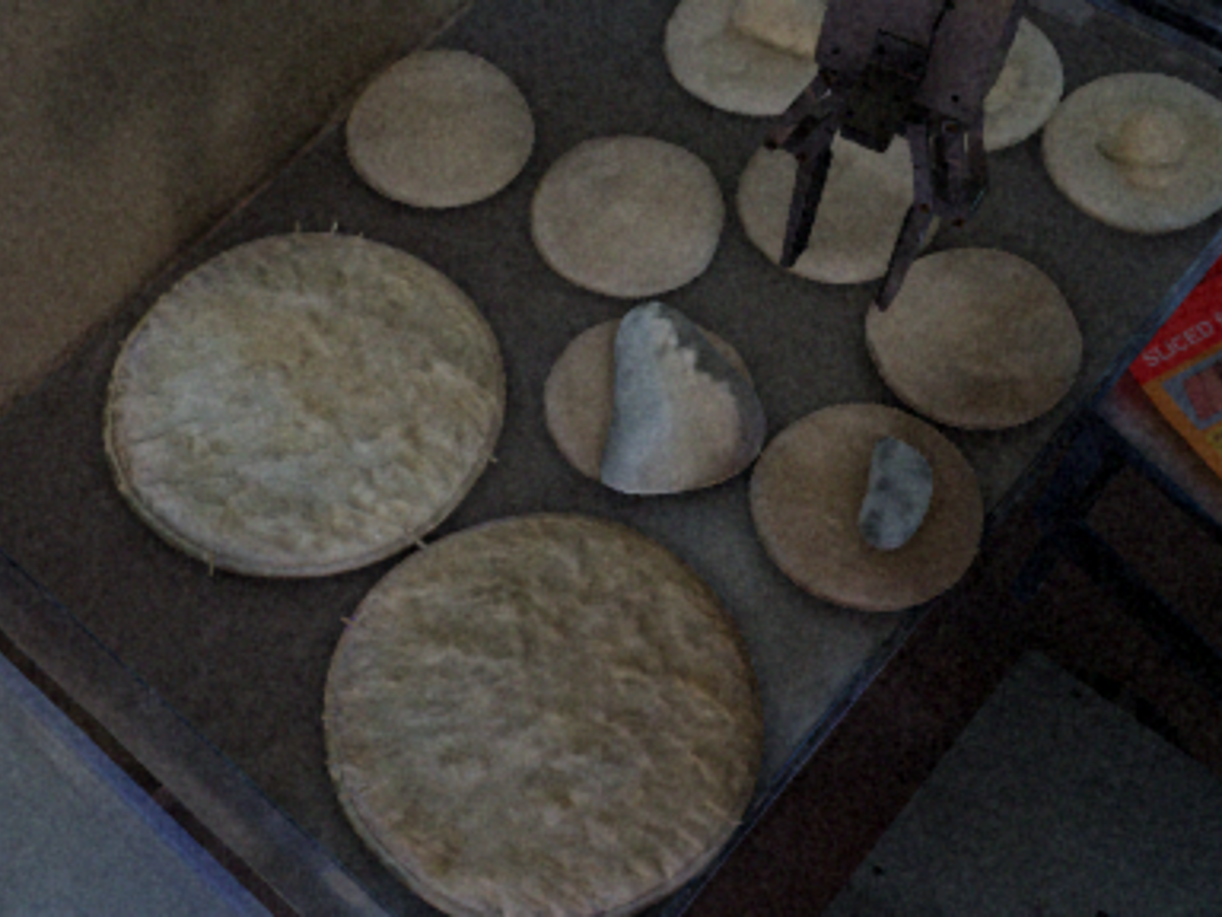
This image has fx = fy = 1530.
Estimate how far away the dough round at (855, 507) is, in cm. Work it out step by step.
True size: about 15.7 cm
Opposite edges: (751, 507), (982, 507)
Size in the image = 982 - 751 = 231 px
Depth = focal length * true size / size in the image = 1530 * 15.7 / 231 = 104.0 cm
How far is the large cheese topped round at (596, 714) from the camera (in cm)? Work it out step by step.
True size: about 28.6 cm
Opposite edges: (325, 714), (763, 714)
Size in the image = 763 - 325 = 438 px
Depth = focal length * true size / size in the image = 1530 * 28.6 / 438 = 99.9 cm
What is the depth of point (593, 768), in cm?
98.0
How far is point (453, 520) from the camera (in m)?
1.088
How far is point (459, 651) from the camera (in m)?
1.024
